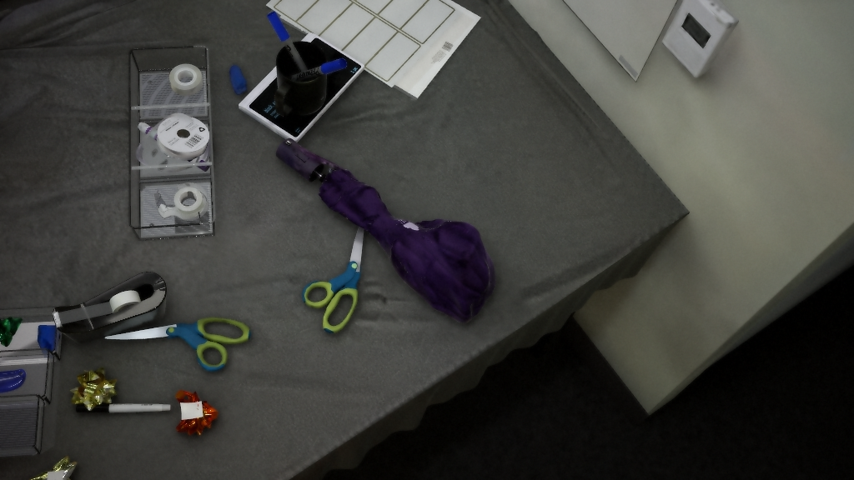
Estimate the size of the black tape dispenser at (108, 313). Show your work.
True size ≈ 15.3 cm
Edges: (62, 332), (166, 290)
Size in the image = sqrt((166 - 62)^2 + (332 - 290)^2) = 112 px
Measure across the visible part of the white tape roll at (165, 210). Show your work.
True size ≈ 8.3 cm
Edges: (156, 208), (207, 197)
Size in the image = sqrt((207 - 156)^2 + (208 - 197)^2) = 52 px
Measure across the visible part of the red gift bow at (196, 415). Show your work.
True size ≈ 5.7 cm
Edges: (196, 391), (197, 432)
Size in the image = sqrt((197 - 196)^2 + (432 - 391)^2) = 41 px
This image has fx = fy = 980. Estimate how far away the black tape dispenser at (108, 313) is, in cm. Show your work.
Depth = focal length * true size / size in the image = 980 * 15.3 / 112 = 133.9 cm
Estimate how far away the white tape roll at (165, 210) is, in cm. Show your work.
Depth = focal length * true size / size in the image = 980 * 8.3 / 52 = 156.4 cm
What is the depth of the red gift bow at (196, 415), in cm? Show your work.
Depth = focal length * true size / size in the image = 980 * 5.7 / 41 = 136.2 cm
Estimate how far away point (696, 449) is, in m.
2.221
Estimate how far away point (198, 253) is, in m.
1.525
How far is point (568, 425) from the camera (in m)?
2.215
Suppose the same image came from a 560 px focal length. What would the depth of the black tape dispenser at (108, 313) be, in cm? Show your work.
Depth = focal length * true size / size in the image = 560 * 15.3 / 112 = 76.5 cm
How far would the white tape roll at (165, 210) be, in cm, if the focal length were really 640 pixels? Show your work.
Depth = focal length * true size / size in the image = 640 * 8.3 / 52 = 102.2 cm
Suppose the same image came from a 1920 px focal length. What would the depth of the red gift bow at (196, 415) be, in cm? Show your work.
Depth = focal length * true size / size in the image = 1920 * 5.7 / 41 = 266.9 cm
